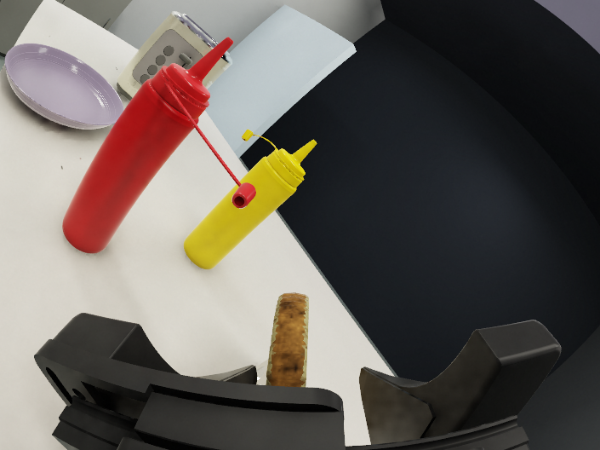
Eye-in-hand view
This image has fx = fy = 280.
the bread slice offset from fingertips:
0.8 cm left, 2.2 cm up and 0.9 cm forward
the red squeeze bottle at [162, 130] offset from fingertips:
8.8 cm left, 12.8 cm up and 4.9 cm forward
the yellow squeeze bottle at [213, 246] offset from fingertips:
10.1 cm left, 0.7 cm up and 14.7 cm forward
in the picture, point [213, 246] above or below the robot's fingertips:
above
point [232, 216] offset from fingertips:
7.7 cm left, 3.9 cm up and 14.9 cm forward
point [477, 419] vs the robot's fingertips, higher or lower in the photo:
lower
